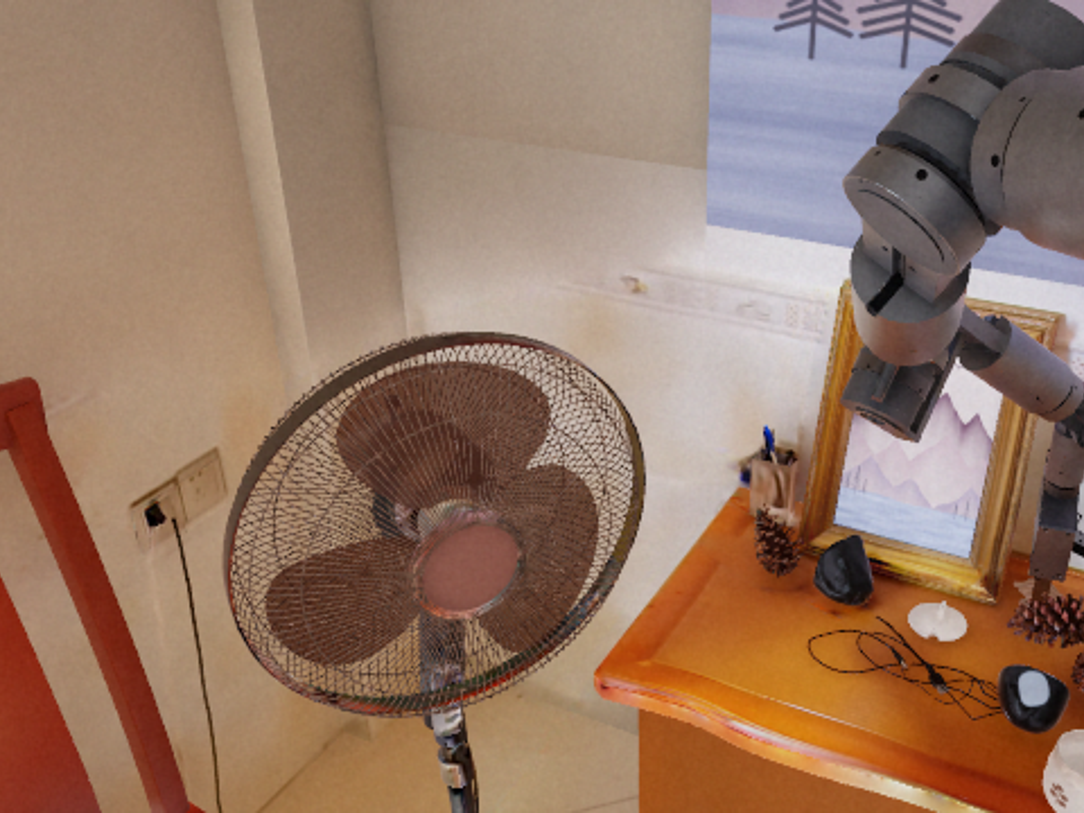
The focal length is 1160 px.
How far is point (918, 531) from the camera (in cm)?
160.2
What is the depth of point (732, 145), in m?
1.59
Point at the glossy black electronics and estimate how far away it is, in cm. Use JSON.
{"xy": [1037, 701], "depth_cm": 131.8}
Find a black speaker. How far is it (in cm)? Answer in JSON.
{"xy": [854, 579], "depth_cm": 153.5}
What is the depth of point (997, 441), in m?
1.53
